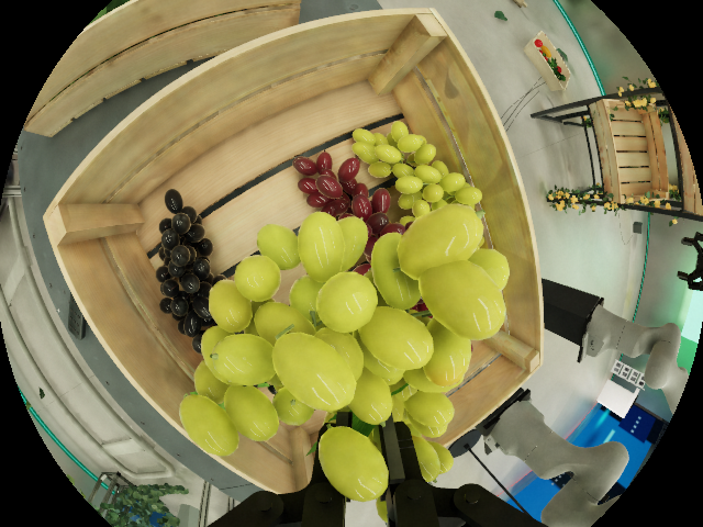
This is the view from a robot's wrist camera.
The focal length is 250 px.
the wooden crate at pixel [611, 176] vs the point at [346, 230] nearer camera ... The point at [346, 230].
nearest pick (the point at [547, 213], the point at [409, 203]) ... The point at [409, 203].
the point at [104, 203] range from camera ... 0.150 meters.
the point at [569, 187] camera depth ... 1.055 meters.
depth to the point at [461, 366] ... 0.070 meters.
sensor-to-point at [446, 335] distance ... 0.076 meters.
